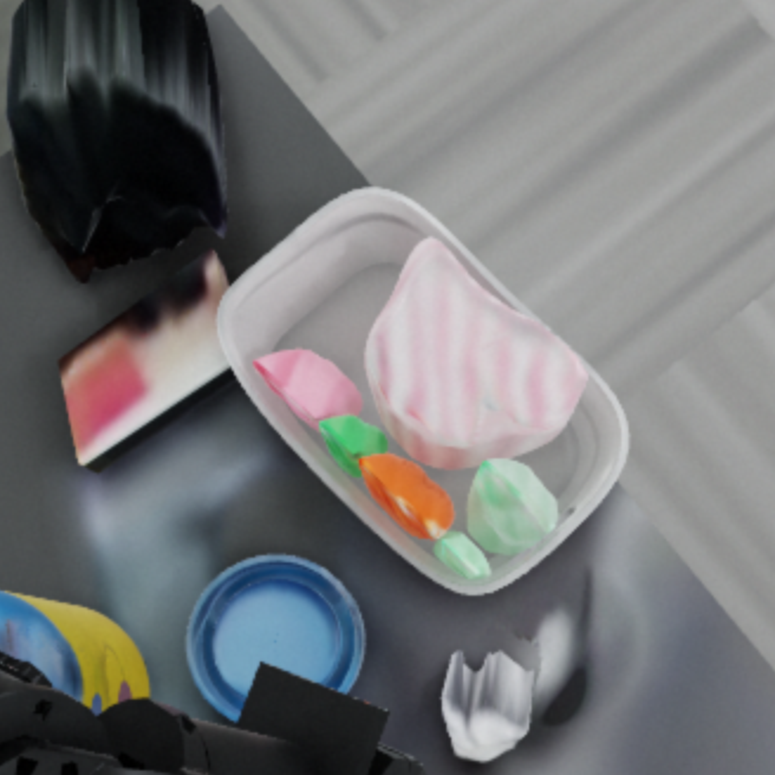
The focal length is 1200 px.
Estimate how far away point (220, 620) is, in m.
0.637
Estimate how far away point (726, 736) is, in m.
0.668
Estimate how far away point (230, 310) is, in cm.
62.6
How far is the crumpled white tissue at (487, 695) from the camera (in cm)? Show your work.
Real size ≈ 6.0 cm
Opposite edges: (481, 762), (491, 652)
Size in the image = √((491 - 481)² + (762 - 652)²) = 110 px
Distance = focal length × real size / size in the image = 1200 × 6.0 / 110 = 65.5 cm
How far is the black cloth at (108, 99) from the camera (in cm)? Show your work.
Real size ≈ 11.7 cm
Opposite edges: (6, 120), (216, 78)
Size in the image = √((216 - 6)² + (120 - 78)²) = 214 px
Distance = focal length × real size / size in the image = 1200 × 11.7 / 214 = 65.6 cm
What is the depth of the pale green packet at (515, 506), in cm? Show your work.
Real size ≈ 4.6 cm
Opposite edges: (468, 506), (557, 506)
Size in the image = 557 - 468 = 89 px
Distance = focal length × real size / size in the image = 1200 × 4.6 / 89 = 62.0 cm
